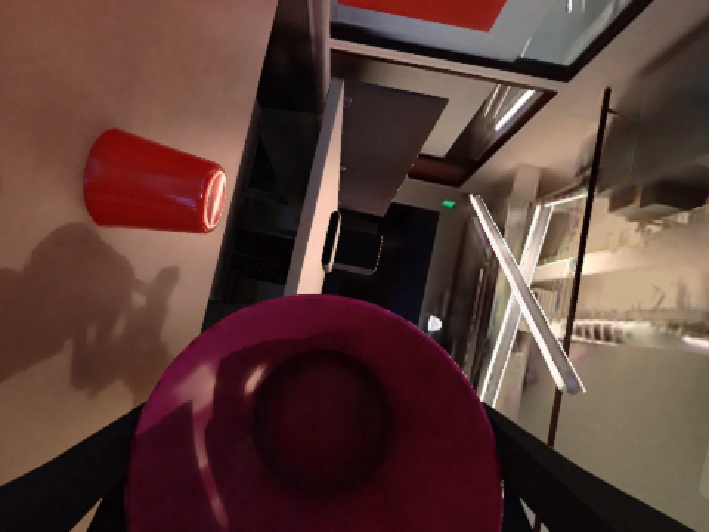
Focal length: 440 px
From the look of it, the red cup @ <180, 194> is 11.8 in from the camera.
The image puts pixel <83, 123> at a depth of 11.0 in.
Pixel <39, 158> appears at a camera distance of 9.7 in.
